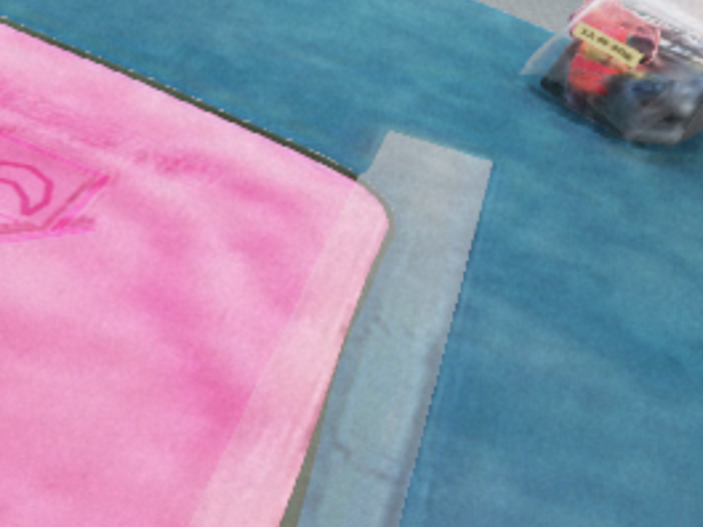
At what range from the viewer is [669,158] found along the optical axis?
0.567 meters

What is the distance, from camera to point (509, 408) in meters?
0.357

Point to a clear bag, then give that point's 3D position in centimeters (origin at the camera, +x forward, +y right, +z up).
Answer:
(661, 33), at (52.8, 16.2, 12.3)

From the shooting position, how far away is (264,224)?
384 millimetres

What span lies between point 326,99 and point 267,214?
0.388 feet

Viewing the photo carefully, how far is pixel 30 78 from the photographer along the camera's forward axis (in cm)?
40.7

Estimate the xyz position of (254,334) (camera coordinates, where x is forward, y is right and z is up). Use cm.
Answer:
(33.4, -3.4, -2.4)

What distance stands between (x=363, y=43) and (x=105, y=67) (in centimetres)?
17.3

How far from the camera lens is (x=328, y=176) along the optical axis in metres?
0.426

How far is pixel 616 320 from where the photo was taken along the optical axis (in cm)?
42.3

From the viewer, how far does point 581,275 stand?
0.441 meters

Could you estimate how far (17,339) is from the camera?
295mm

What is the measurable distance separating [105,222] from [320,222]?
0.297 feet

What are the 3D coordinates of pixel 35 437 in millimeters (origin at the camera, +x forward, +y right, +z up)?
(271, -89, -49)
